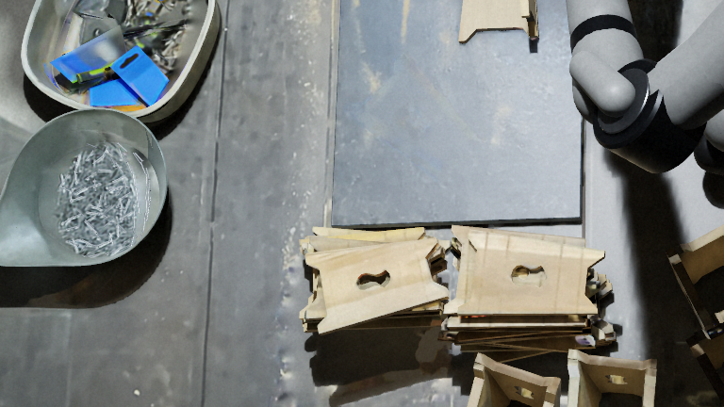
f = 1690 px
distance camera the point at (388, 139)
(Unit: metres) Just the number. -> 2.15
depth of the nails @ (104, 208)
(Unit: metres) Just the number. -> 2.20
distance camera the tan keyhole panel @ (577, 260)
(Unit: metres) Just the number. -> 1.90
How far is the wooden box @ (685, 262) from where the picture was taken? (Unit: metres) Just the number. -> 1.92
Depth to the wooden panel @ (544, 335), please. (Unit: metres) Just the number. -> 1.95
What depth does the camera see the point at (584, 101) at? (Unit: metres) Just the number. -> 1.56
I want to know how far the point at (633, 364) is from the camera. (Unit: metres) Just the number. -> 1.88
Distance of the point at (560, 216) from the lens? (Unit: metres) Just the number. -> 2.07
